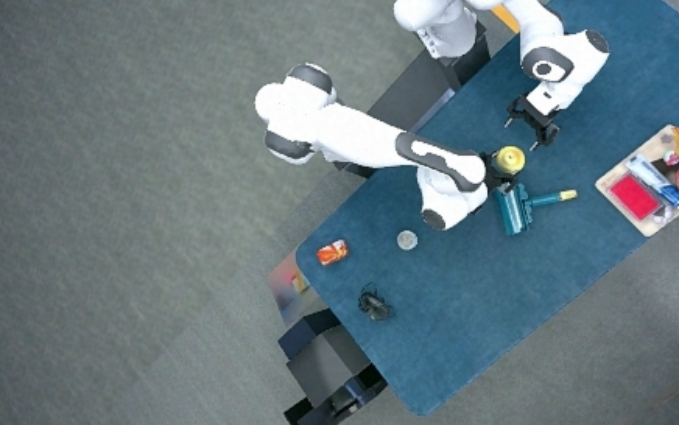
Determine the distance from the surface at (363, 154) to the dark box seen at (344, 405).
1.45 meters.
How far off is the beige board seen at (665, 215) from whoever took this picture?
1.43 meters.
Tell me the distance from the camera to the teal lint roller seen at (508, 204).
1.54 meters.
Where along the depth axis is the dark box seen at (344, 405), counting from the camera?
2.20 meters.
